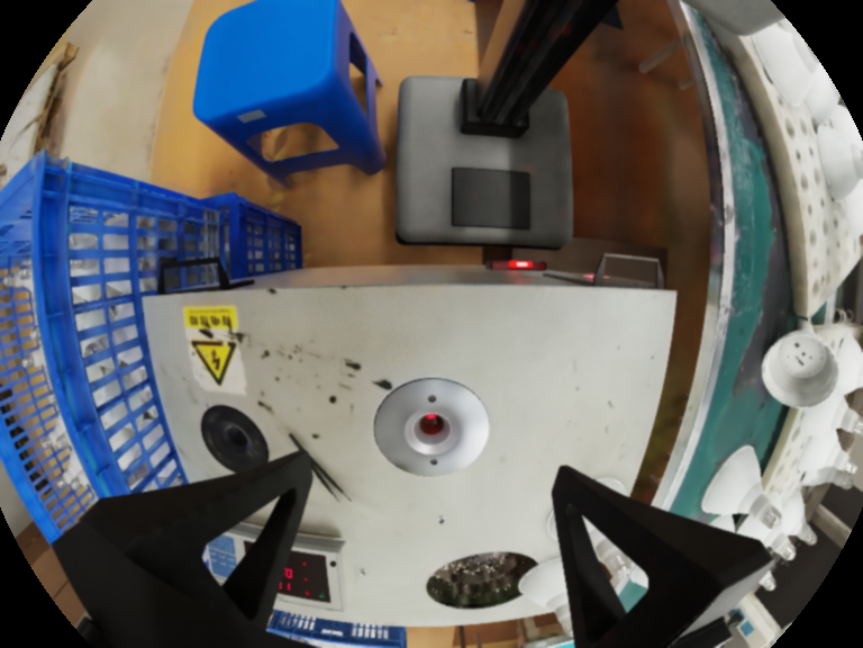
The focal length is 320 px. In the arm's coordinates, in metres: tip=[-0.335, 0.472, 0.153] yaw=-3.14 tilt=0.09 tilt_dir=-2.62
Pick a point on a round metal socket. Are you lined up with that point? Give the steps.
Round metal socket: pixel (446, 451)
Where the gripper would land: (425, 335)
Error right in the image ~ 0.027 m
Error up in the image ~ -0.127 m
Image right, in the arm's axes = (cos(yaw), sin(yaw)) = (cos(-3.14), sin(-3.14)) = (-1.000, -0.002)
Image up, in the arm's axes = (-sin(yaw), cos(yaw)) = (0.002, -1.000)
Move = error right * image right + error up * image up = 0.027 * (-1.000, -0.002) + (-0.127) * (0.002, -1.000) = (-0.027, 0.127) m
New position = tip + move = (-0.335, 0.472) + (-0.027, 0.127) = (-0.362, 0.599) m
Length of the move = sqrt((-0.027)**2 + 0.127**2) = 0.130 m
Lined up (within 0.02 m)? 0.130 >= 0.02, so no
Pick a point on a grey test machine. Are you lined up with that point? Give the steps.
Grey test machine: pixel (293, 330)
Where the gripper would land: (425, 335)
Error right in the image ~ -0.129 m
Error up in the image ~ 0.000 m
Image right, in the arm's axes = (cos(yaw), sin(yaw)) = (cos(-3.14), sin(-3.14)) = (-1.000, -0.002)
Image up, in the arm's axes = (-sin(yaw), cos(yaw)) = (0.002, -1.000)
Move = error right * image right + error up * image up = -0.129 * (-1.000, -0.002) + 0.000 * (0.002, -1.000) = (0.129, 0.000) m
New position = tip + move = (-0.335, 0.472) + (0.129, 0.000) = (-0.206, 0.472) m
Length of the move = sqrt(0.129**2 + 0.000**2) = 0.129 m
Lined up (within 0.02 m)? 0.129 >= 0.02, so no
